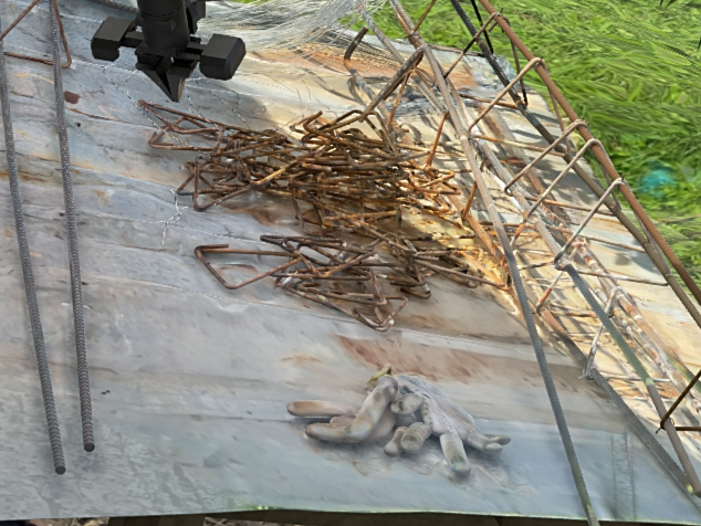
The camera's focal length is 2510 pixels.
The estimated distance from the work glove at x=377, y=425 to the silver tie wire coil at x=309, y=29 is 1.05 meters.
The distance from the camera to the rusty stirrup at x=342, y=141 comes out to 3.28 meters.
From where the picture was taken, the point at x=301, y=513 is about 2.89 meters away.
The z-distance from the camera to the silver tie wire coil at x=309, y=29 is 3.69 meters.
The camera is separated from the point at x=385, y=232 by 3.29 meters.
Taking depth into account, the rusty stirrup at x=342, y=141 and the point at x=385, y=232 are 0.13 meters apart.
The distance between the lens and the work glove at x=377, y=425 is 2.78 meters.
